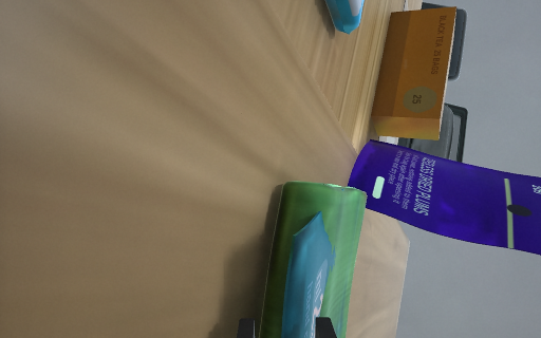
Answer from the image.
forward reach from fingertips to the orange box near (410, 87) (millimetres) = 274
required lateral move for the orange box near (410, 87) = right
required end effector move to reach the teal sachet near (311, 276) (millimetres) = 15 right, 21 up and 18 forward
Gripper-view vertical move to the orange box near (410, 87) = up
TCP aim correction toward the point at (425, 171) (millimetres) = 168 right and 32 up
distance from fingertips to the point at (388, 55) (millimetres) = 381
the point at (425, 171) forward separation from the gripper tips along the tool axis (millimetres) = 217
